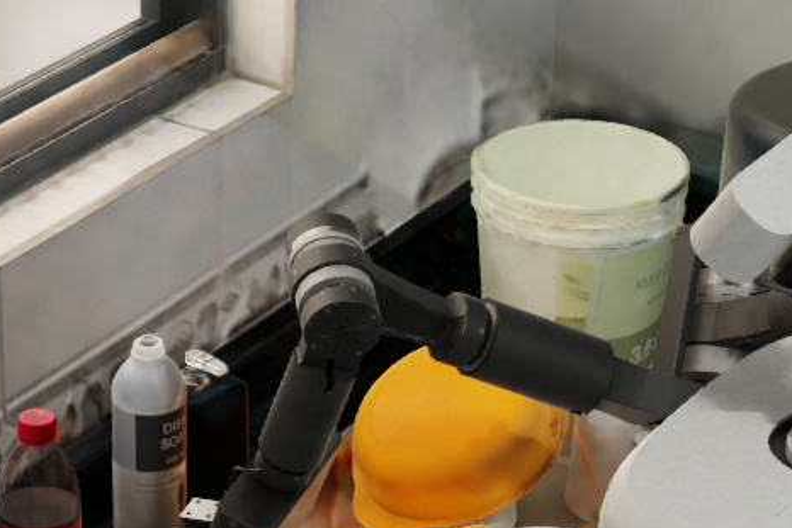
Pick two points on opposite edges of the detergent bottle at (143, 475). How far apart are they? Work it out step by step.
True span ≈ 5.7 cm
Opposite edges: (112, 475), (184, 475)
Apparent span = 184 - 112 = 72 px
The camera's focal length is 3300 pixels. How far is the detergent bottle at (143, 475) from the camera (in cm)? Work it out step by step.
Distance from the camera = focal length * true span / apparent span = 3300 * 5.7 / 72 = 261.2 cm
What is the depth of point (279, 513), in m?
2.362
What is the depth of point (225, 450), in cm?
266.3
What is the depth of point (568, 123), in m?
3.033
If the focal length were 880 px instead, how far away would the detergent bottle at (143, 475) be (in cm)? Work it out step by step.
Distance from the camera = focal length * true span / apparent span = 880 * 5.7 / 72 = 69.7 cm
